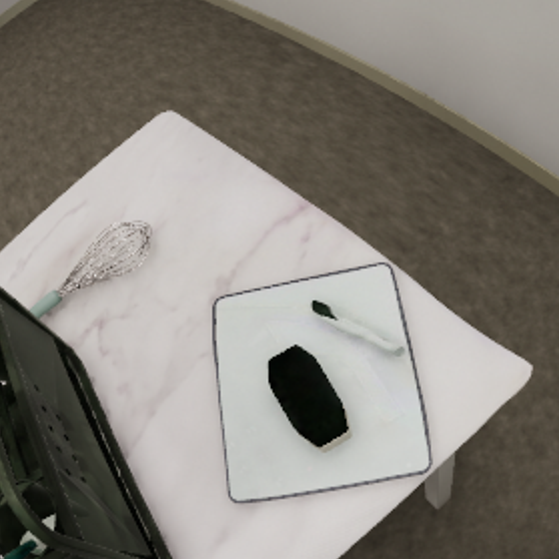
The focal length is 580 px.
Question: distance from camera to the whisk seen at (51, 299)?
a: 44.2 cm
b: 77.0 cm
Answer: b

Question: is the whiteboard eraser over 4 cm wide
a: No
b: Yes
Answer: b

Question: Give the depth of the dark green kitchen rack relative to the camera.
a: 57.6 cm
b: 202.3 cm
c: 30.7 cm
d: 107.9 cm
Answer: a

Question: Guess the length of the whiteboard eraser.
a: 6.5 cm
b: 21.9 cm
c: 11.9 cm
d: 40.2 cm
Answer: c

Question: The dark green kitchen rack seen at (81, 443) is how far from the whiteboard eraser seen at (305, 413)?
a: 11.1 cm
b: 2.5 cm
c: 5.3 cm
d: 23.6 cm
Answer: d

